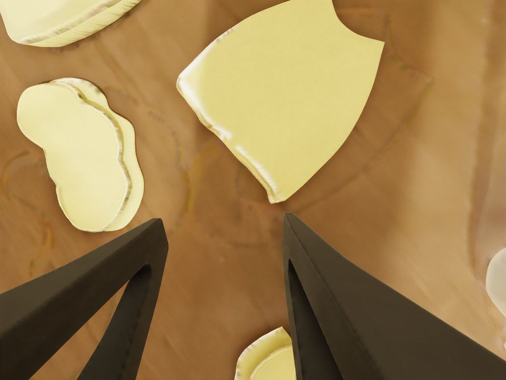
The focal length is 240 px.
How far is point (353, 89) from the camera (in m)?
0.13
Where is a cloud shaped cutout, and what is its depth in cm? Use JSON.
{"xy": [137, 184], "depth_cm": 14.4}
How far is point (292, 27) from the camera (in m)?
0.14
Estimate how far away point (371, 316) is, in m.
0.03
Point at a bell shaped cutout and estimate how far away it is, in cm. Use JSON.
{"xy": [290, 58], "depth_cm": 13.6}
